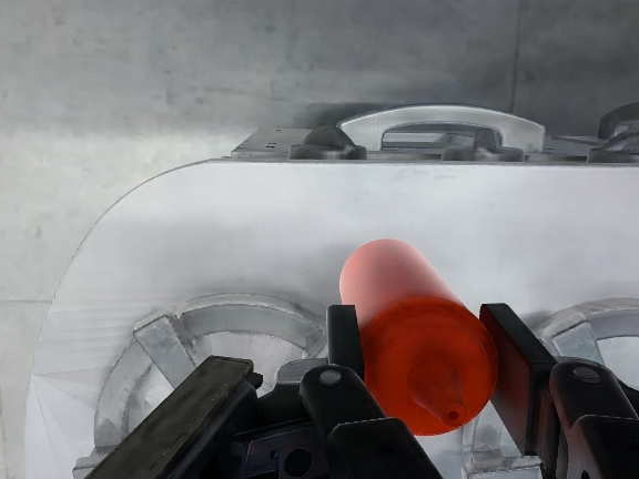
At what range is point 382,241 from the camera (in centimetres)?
23.0

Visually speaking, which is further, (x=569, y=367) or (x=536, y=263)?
(x=536, y=263)

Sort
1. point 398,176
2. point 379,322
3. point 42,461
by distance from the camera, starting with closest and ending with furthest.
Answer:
point 379,322 → point 398,176 → point 42,461

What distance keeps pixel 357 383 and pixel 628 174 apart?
0.204 metres

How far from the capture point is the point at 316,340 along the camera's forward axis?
265mm

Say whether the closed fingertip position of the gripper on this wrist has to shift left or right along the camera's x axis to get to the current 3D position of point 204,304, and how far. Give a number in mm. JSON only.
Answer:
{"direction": "left", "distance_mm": 75}

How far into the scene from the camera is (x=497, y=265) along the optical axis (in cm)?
27.8

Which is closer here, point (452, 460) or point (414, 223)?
point (414, 223)

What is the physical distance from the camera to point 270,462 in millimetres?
114

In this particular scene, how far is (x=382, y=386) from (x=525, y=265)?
0.504 feet

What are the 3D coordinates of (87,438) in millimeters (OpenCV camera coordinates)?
(-109, 94, 289)

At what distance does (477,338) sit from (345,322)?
3.1cm

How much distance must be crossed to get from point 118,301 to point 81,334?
2.4 centimetres

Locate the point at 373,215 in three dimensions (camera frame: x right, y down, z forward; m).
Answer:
(0.023, -0.010, 0.271)

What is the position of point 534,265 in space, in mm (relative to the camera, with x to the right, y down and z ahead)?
(94, 11, 279)

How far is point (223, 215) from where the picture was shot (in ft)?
0.881

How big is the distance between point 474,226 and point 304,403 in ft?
0.569

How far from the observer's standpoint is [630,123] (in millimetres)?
482

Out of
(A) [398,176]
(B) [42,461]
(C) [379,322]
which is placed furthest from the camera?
(B) [42,461]

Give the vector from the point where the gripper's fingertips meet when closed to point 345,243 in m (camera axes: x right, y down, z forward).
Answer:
(-0.014, -0.025, 0.104)

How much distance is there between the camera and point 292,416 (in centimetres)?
11.7

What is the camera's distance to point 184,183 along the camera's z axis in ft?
0.868

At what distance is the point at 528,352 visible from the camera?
5.39 inches

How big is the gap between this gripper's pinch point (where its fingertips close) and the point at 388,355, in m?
0.025

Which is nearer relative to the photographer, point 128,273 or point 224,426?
point 224,426

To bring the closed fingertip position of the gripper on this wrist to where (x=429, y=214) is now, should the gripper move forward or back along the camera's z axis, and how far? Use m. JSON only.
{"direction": "forward", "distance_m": 0.103}

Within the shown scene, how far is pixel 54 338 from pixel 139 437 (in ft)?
0.673
